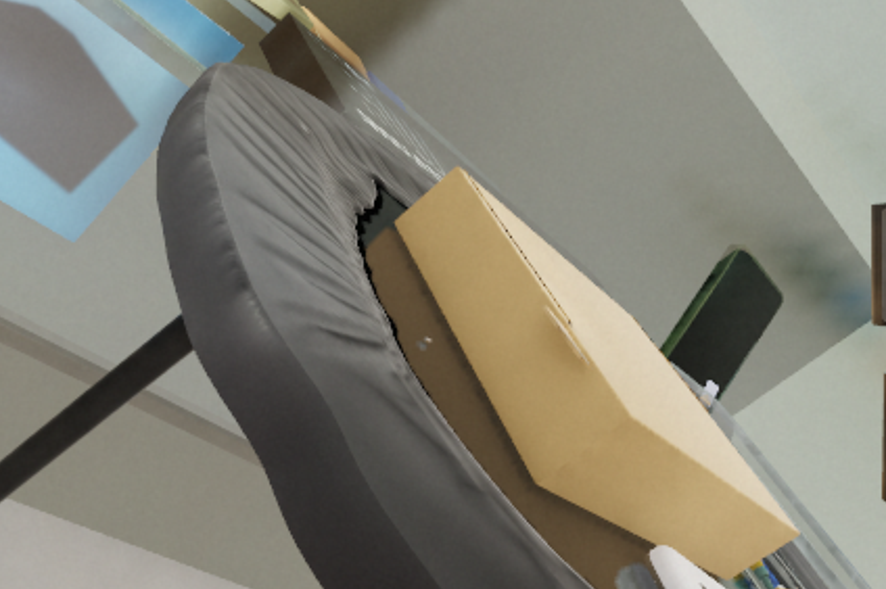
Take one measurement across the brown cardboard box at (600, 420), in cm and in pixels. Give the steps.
Real size ≈ 24.4 cm
Endpoints: (423, 196), (727, 580)
Apparent size = sqrt((727 - 423)^2 + (580 - 196)^2) = 490 px
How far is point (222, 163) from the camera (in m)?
0.283
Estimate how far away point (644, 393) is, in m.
0.347
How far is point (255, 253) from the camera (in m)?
0.250
